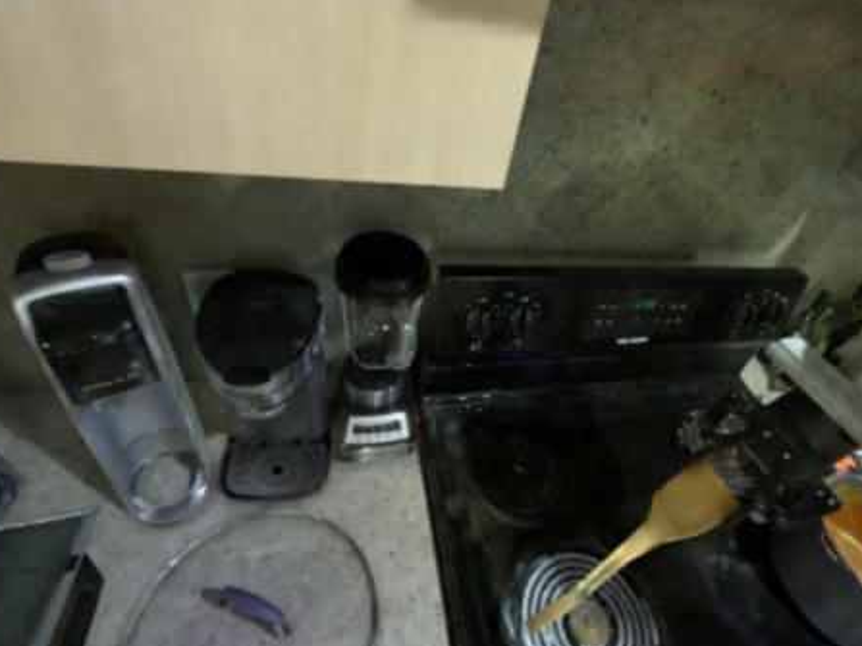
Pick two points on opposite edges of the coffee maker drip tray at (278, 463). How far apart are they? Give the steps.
Physical size: about 8.9 cm
Edge pixels: (275, 441), (278, 493)
Size in pixels = sqrt((278 - 275)^2 + (493 - 441)^2) = 52 px
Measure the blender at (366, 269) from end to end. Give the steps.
Physical size: about 13.8 cm
Edge pixels: (331, 269), (430, 269)
Size in pixels = 430 - 331 = 99 px
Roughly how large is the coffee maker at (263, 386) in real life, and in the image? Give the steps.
Physical size: about 37.1 cm
Edge pixels: (255, 268), (271, 502)
Size in pixels = sqrt((271 - 255)^2 + (502 - 268)^2) = 235 px
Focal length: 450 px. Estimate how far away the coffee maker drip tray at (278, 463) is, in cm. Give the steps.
Depth = focal length * physical size / size in pixels = 450 * 8.9 / 52 = 77.0 cm
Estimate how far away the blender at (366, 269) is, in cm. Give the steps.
Depth = focal length * physical size / size in pixels = 450 * 13.8 / 99 = 62.7 cm
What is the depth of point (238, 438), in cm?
77.3
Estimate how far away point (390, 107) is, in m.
0.327
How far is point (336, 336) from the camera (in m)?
0.872
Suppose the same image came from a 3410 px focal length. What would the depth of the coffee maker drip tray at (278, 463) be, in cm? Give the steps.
Depth = focal length * physical size / size in pixels = 3410 * 8.9 / 52 = 583.6 cm
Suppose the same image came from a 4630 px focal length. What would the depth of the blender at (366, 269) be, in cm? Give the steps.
Depth = focal length * physical size / size in pixels = 4630 * 13.8 / 99 = 645.4 cm
